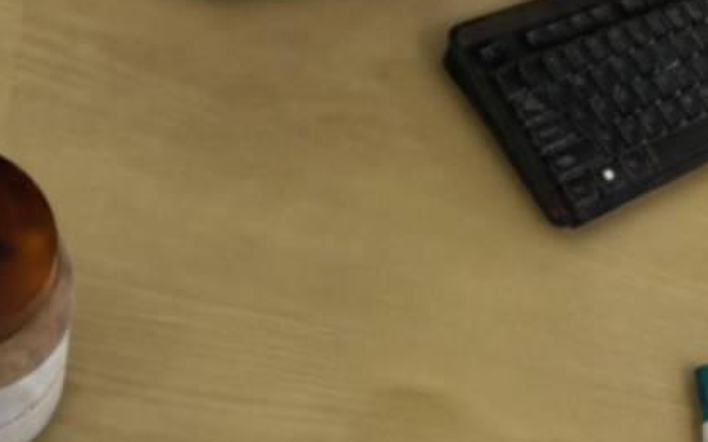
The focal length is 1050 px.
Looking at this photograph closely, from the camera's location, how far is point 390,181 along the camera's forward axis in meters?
0.591

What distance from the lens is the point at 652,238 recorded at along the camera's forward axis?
62.8 cm

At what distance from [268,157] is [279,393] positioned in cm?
13.6

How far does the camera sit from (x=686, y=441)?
0.563m

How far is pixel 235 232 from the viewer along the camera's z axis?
545 millimetres

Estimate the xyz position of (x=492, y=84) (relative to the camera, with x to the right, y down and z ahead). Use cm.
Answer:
(8.2, -7.9, 61.7)

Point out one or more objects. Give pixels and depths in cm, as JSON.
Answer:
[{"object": "black keyboard", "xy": [630, 72], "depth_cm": 65.7}]

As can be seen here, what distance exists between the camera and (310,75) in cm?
61.1

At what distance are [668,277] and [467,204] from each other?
0.131 m

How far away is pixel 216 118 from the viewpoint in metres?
0.577

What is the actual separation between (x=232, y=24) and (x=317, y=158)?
0.096 m

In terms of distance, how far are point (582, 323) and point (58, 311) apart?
30.9 cm

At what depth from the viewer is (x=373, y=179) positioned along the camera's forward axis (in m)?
0.588

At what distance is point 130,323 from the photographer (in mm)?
503

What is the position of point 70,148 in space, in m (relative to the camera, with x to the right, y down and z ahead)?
(-0.142, -0.036, 0.542)
